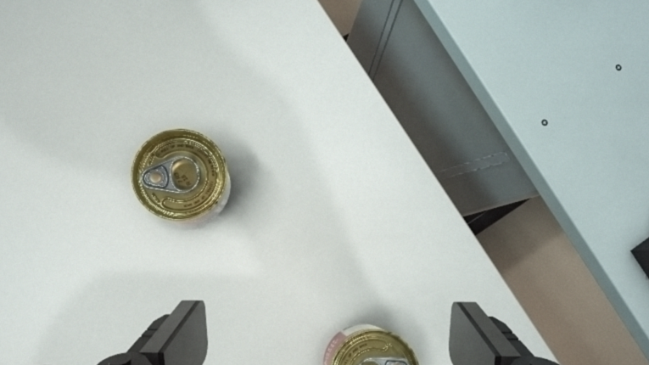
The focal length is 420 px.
**Please check if the can at pixel x=190, y=163's width goes beyond 10 cm.**
no

**What's the distance from my viewpoint to the can at pixel x=190, y=163? Give it in cm. No need to be exact. Tell me briefly.**
Estimated at 24 cm.

